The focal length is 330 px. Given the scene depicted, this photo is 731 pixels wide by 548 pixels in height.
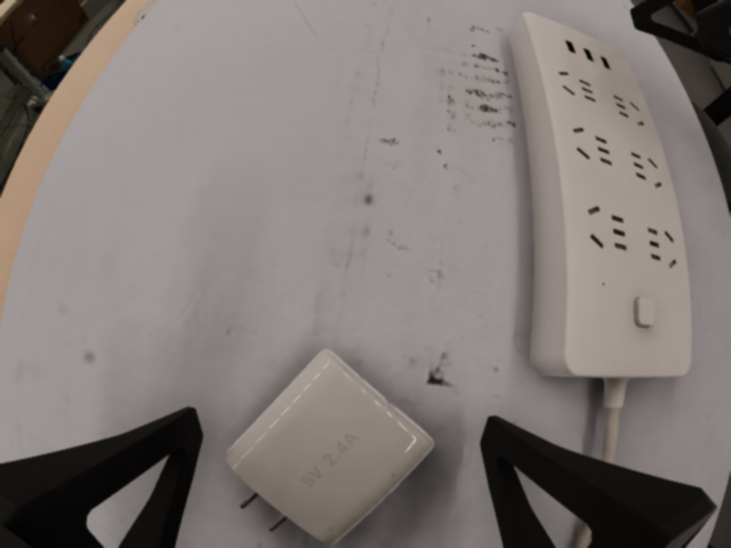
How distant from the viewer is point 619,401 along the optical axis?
0.348 feet

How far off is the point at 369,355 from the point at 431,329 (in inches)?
1.02

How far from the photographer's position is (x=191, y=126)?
0.145 m

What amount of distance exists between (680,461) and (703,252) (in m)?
0.137

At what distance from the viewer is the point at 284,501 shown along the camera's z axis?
3.27 inches

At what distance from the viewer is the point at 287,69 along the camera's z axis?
0.156 m

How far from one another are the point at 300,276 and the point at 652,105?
0.966 feet

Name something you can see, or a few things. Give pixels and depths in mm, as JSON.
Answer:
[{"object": "white power strip", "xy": [589, 308], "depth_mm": 104}, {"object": "white usb wall charger", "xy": [306, 459], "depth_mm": 87}]

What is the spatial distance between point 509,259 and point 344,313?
0.074m

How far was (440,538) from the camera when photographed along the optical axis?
0.345ft

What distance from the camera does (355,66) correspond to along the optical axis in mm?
157

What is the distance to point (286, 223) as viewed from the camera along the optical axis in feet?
0.440

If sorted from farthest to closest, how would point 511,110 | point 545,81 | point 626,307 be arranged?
point 511,110, point 545,81, point 626,307

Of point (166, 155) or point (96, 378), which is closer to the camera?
point (96, 378)

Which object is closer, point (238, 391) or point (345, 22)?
point (238, 391)

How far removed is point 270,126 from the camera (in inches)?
5.74

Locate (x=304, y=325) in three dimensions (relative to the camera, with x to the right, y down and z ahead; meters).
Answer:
(-0.023, 0.020, 0.125)

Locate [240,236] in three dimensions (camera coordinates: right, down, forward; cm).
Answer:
(-5.2, -1.5, 13.2)
